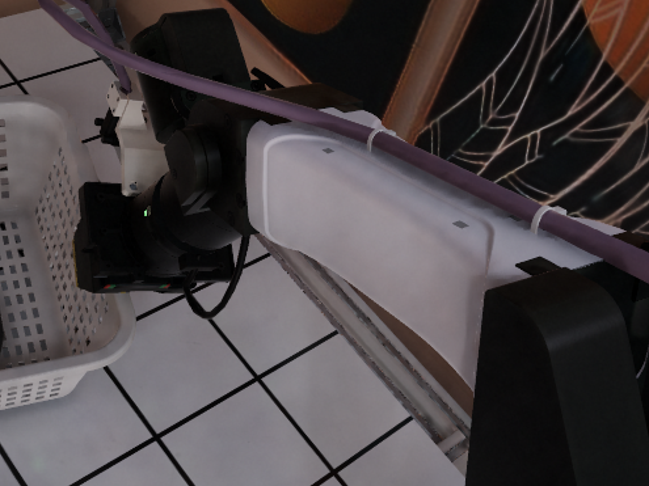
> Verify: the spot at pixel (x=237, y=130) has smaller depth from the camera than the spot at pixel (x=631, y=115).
yes
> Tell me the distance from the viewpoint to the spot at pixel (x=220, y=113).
40.7 cm
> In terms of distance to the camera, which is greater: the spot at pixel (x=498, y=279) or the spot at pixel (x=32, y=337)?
the spot at pixel (x=32, y=337)
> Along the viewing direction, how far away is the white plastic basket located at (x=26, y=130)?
72.7 cm
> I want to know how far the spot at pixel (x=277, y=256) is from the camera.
89.3 cm
